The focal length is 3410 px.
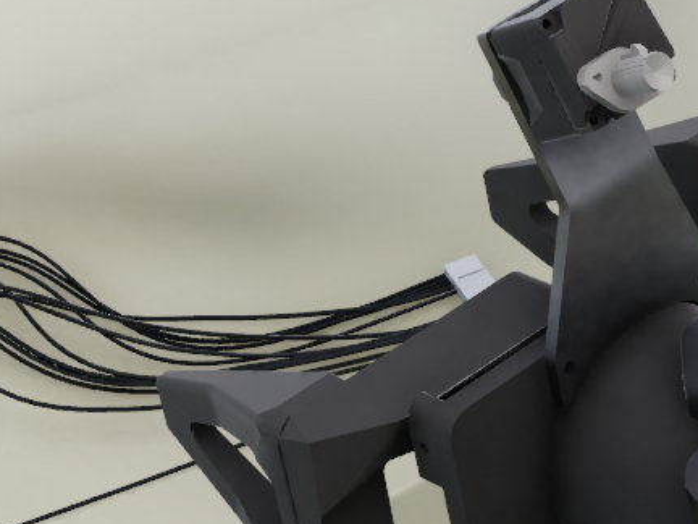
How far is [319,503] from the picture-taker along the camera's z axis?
0.689m

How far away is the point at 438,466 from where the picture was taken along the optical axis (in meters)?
0.690

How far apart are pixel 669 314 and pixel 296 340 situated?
0.233m

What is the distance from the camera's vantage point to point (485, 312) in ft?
2.331

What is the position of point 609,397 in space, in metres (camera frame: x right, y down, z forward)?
(0.053, 0.027, 0.693)

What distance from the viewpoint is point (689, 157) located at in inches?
29.72

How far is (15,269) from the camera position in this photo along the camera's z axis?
3.097ft

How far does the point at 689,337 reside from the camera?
68.4 cm

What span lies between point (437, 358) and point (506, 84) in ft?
0.202

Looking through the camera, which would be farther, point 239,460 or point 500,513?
point 239,460

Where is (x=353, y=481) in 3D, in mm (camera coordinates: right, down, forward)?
(1, 44, 692)

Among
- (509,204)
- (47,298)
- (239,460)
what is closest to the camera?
(239,460)

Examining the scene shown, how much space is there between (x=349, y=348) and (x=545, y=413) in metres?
0.225

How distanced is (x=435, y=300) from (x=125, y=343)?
0.086 meters

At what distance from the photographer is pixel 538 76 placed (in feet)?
2.189

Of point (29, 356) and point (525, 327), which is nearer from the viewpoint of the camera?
point (525, 327)

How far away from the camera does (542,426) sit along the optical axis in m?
0.699
